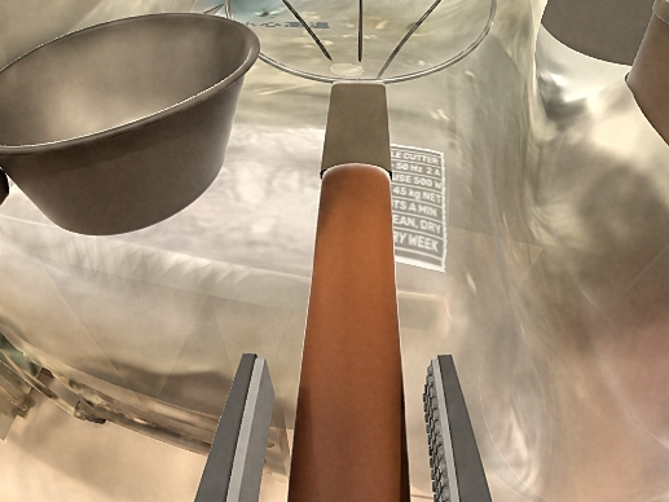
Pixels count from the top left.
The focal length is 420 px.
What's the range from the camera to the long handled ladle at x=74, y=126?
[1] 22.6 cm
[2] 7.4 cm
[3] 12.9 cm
1
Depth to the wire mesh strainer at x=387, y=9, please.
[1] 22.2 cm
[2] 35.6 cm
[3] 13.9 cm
2
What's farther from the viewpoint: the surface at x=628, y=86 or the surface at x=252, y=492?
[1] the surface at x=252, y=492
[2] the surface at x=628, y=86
2
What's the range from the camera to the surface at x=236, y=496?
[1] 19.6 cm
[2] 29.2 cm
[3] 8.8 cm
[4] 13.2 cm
3
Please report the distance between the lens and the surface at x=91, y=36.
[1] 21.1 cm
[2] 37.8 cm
1
